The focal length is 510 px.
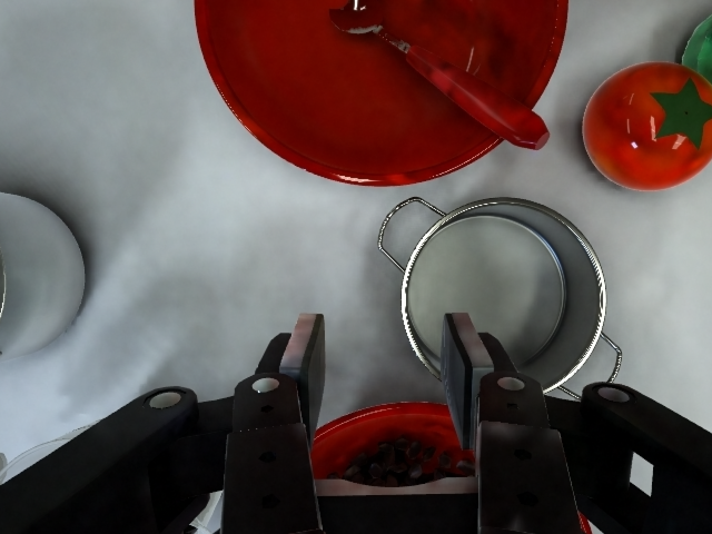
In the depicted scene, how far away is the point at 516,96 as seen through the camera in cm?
22.8

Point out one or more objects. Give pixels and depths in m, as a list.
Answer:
- red tomato (660, 101): 0.227 m
- metal container (481, 249): 0.276 m
- red spoon (431, 66): 0.233 m

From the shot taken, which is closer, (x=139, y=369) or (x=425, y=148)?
(x=425, y=148)

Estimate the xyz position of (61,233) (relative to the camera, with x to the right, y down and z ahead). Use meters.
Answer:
(-0.154, -0.018, 0.272)

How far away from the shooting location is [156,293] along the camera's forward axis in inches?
11.13

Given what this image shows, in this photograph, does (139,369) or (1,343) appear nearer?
(1,343)

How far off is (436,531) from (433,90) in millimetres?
241

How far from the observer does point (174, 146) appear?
281mm

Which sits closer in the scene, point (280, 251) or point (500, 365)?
point (500, 365)

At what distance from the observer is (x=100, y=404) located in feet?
0.935

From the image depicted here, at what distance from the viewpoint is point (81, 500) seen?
76mm

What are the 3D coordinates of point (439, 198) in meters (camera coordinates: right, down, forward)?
(0.046, -0.037, 0.277)

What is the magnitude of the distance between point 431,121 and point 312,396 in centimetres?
18.5

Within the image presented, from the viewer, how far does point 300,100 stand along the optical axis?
265mm

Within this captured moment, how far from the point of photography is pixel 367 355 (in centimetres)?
28.0

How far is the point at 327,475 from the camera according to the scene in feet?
0.875

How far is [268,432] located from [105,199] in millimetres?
244

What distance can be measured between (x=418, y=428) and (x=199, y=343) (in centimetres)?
12.7
